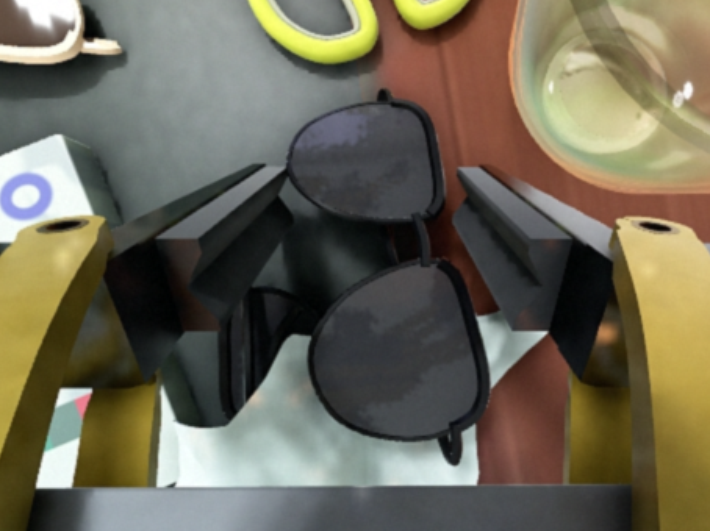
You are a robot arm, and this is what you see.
Where does the spot at (532, 166) sit laterally compared with the fingertips? (Unit: centimeters)
Just about 7 centimeters right.
How far do I shift left or right to line up with the spot at (623, 203)? (Unit: centimeters)
10 centimeters right.
Teleop check — nudging the hand 3 centimeters forward, would it still be short of the spot at (532, 166)?
No
